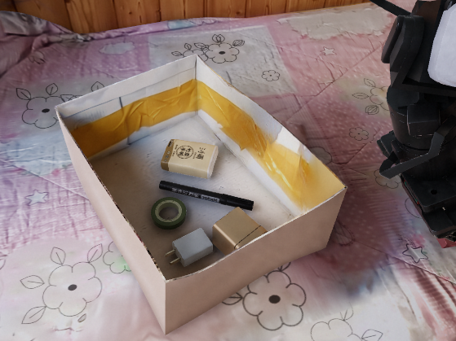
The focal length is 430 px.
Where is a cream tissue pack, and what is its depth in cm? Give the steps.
Location: (183, 161)
Opposite edges: (164, 152), (214, 162)
Apparent size = √((214 − 164)² + (162 − 152)²) = 51 px
Actual size ≈ 7.6 cm
Distance from the camera = focal length × actual size ÷ apparent size = 430 × 7.6 ÷ 51 = 64.1 cm
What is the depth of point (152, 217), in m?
0.581
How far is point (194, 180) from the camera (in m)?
0.639
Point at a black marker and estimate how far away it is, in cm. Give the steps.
Location: (182, 188)
Opposite edges: (159, 184), (221, 198)
Apparent size = √((221 − 159)² + (198 − 184)²) = 64 px
Actual size ≈ 9.1 cm
Distance from the camera = focal length × actual size ÷ apparent size = 430 × 9.1 ÷ 64 = 61.1 cm
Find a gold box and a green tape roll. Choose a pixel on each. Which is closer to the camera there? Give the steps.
Gold box: pixel (240, 221), depth ≈ 53.3 cm
Green tape roll: pixel (163, 203), depth ≈ 59.8 cm
Depths: 53.3 < 59.8
Closer to the camera: gold box
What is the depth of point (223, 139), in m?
0.686
